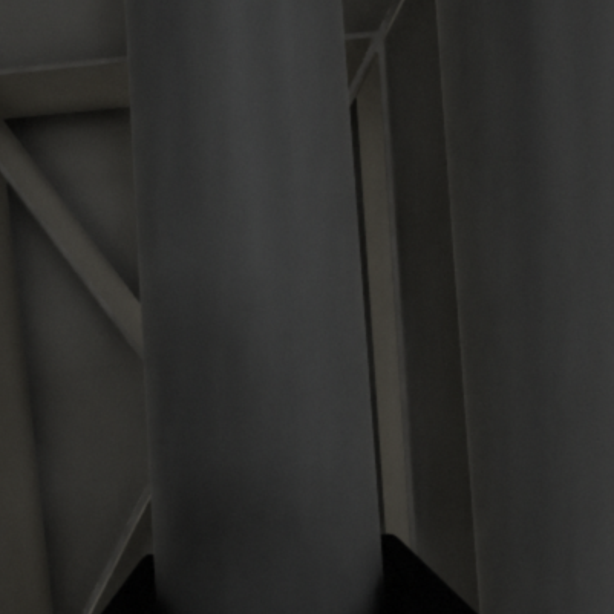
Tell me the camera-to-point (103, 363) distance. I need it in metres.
about 0.197 meters

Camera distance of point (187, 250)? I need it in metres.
about 0.083 meters

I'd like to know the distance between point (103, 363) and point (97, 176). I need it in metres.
about 0.058 meters

